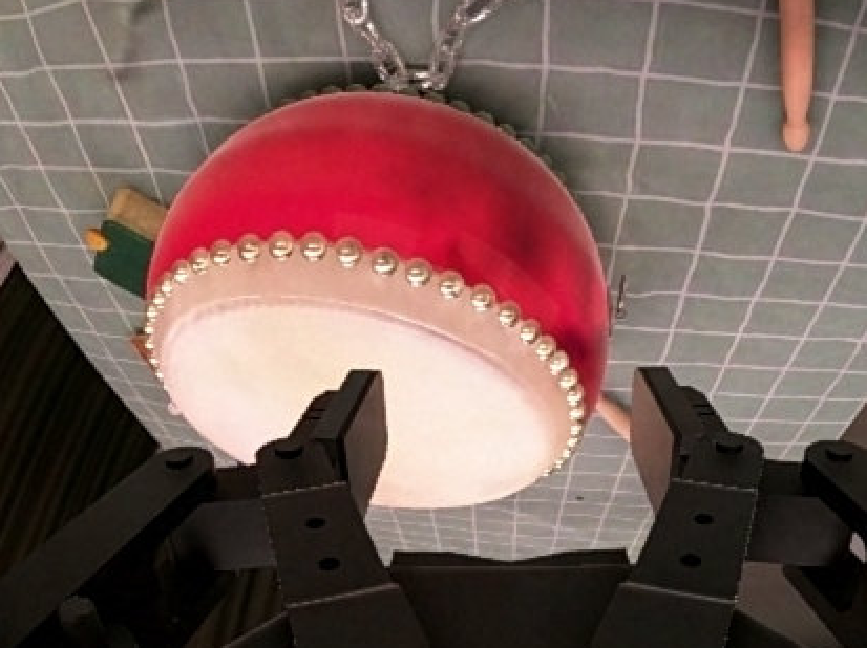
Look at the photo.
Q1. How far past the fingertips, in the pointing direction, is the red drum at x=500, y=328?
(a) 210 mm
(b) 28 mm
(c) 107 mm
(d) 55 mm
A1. c

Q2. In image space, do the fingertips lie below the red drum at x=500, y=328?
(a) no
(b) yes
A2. b

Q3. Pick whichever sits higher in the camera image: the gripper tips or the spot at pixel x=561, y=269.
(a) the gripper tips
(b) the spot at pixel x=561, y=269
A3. b

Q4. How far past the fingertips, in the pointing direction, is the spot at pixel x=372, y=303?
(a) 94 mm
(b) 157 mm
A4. a

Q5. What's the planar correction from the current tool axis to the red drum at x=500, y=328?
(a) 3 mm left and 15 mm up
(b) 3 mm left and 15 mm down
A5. b

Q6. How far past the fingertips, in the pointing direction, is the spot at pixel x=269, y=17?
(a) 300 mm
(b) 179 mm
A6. b

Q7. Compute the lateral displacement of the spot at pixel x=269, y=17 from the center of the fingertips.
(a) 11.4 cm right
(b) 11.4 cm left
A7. b

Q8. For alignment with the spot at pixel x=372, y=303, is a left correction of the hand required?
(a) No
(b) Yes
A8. b

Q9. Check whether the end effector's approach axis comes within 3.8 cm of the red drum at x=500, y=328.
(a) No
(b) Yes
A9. b

